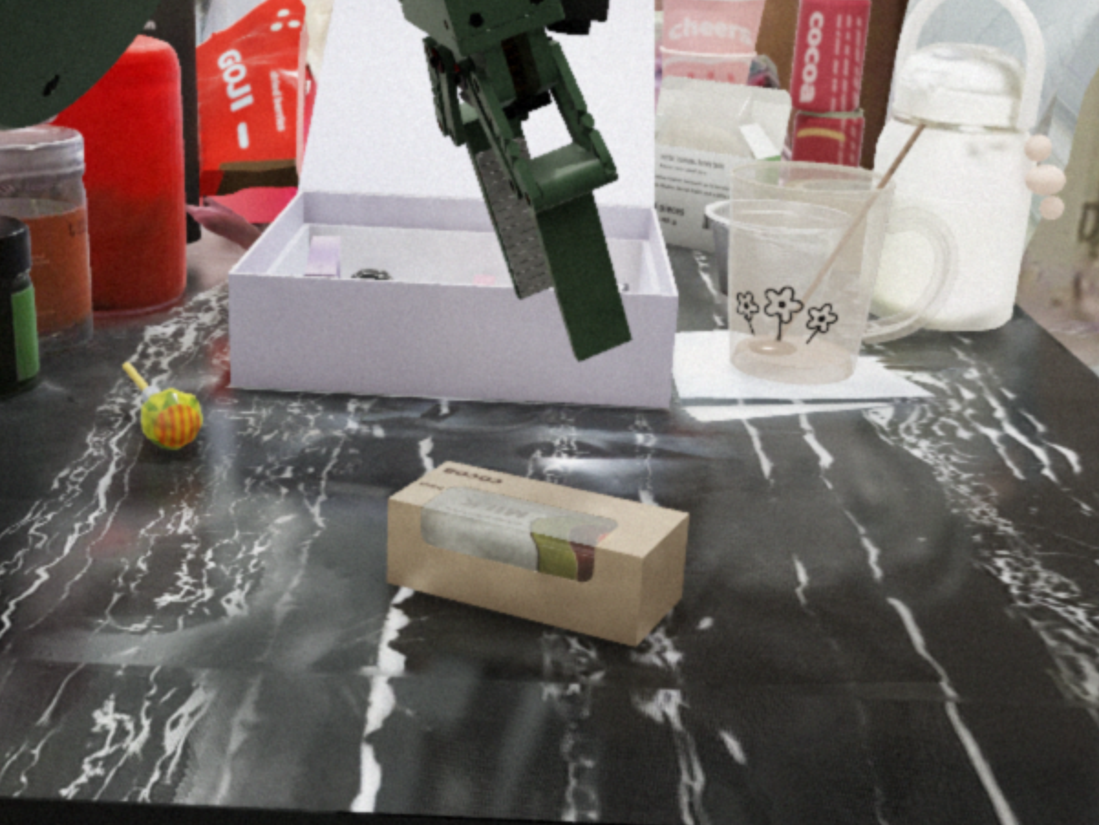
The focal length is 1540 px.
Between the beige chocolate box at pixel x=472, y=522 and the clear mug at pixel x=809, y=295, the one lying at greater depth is the clear mug.
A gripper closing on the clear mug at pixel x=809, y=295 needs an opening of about 0.117m.
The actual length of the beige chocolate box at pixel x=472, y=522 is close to 0.110m.
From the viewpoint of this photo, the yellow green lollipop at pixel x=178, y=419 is 0.680m away.
